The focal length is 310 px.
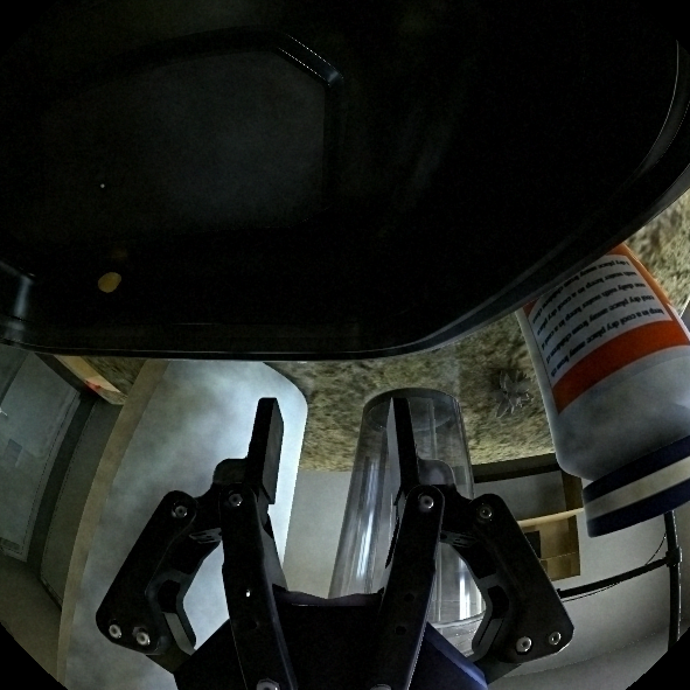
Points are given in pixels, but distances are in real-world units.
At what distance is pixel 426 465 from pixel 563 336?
0.060m

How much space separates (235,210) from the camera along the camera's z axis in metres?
0.085

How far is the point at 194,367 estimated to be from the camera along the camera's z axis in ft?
0.507

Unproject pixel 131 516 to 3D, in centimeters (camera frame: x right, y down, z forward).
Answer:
(-9.5, 7.6, 9.9)

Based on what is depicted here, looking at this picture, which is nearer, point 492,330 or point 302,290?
point 302,290

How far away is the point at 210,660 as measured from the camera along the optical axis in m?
0.044

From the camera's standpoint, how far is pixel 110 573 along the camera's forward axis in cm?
7.8

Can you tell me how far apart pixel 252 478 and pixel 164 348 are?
7.1 centimetres

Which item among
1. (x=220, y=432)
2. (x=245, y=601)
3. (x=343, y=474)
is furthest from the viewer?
(x=343, y=474)

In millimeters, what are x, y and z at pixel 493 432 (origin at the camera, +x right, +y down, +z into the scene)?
(129, 77, 241)

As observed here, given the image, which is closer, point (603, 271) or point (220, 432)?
point (603, 271)

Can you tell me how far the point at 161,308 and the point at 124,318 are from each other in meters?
0.021

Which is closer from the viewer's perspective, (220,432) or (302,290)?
(302,290)

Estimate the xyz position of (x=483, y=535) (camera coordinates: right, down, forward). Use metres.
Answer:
(0.040, 0.055, 0.071)

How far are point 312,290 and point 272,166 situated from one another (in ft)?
0.193

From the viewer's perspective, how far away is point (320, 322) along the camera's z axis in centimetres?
12.2

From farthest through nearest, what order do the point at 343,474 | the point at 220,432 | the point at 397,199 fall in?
the point at 343,474 > the point at 220,432 > the point at 397,199

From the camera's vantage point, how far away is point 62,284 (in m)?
0.111

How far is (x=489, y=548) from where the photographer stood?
2.70 inches

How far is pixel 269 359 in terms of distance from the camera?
12.5 cm

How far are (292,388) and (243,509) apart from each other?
121 mm

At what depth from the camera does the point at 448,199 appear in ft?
0.227

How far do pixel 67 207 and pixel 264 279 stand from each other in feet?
0.276
